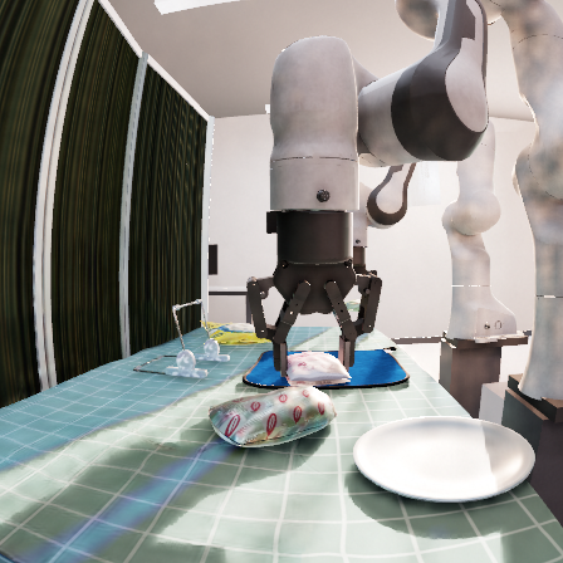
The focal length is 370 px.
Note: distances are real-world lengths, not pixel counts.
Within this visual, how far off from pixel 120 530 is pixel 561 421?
1.584 feet

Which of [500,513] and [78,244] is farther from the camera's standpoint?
[78,244]

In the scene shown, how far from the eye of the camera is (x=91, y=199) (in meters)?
0.977

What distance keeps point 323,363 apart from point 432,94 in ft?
0.888

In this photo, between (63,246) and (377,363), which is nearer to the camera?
(377,363)

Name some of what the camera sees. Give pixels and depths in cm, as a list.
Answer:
- stand (187, 360): 64.5 cm
- white dish (502, 465): 27.3 cm
- pink packet (300, 375): 34.0 cm
- silver packet (283, 410): 39.3 cm

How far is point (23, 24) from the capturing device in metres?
0.524

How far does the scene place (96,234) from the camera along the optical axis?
40.30 inches

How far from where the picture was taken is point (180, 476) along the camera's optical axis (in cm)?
29.9

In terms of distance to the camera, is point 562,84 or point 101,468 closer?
point 101,468

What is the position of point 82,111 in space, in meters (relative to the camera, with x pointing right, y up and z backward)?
(-0.581, 0.482, -0.868)

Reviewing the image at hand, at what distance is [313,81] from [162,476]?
1.266ft

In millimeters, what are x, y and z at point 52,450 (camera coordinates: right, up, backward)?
(-245, -183, -310)

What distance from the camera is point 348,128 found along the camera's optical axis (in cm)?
31.3

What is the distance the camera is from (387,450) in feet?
1.130

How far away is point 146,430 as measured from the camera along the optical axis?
0.398 m

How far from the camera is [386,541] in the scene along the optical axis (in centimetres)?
20.6

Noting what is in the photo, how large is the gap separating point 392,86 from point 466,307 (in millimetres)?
728
